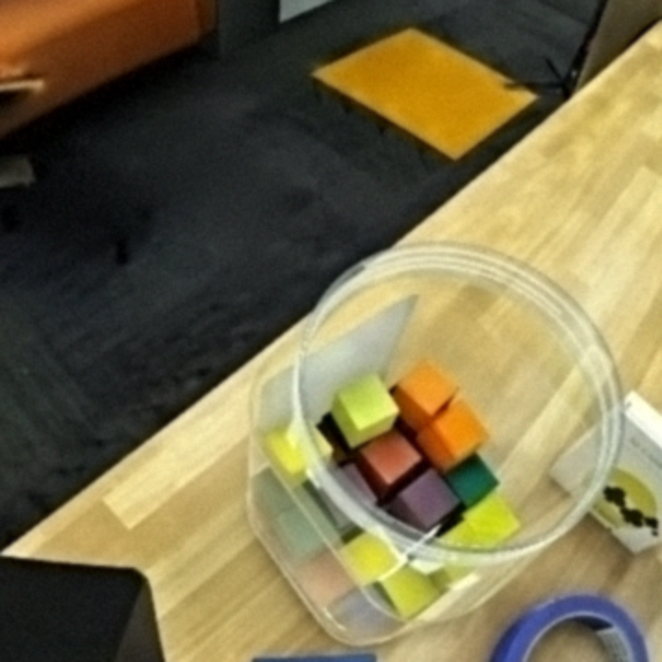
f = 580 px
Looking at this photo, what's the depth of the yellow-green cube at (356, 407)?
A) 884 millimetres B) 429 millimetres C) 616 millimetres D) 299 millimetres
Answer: D) 299 millimetres
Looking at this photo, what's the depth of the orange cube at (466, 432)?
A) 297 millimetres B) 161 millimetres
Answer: A) 297 millimetres
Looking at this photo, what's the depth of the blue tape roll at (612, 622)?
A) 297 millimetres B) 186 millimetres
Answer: A) 297 millimetres
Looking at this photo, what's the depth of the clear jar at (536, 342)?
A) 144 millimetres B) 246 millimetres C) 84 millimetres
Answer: B) 246 millimetres
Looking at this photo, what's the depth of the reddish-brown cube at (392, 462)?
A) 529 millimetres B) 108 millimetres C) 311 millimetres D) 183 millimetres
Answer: C) 311 millimetres
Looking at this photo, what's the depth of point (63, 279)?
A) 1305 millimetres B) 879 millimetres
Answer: A) 1305 millimetres
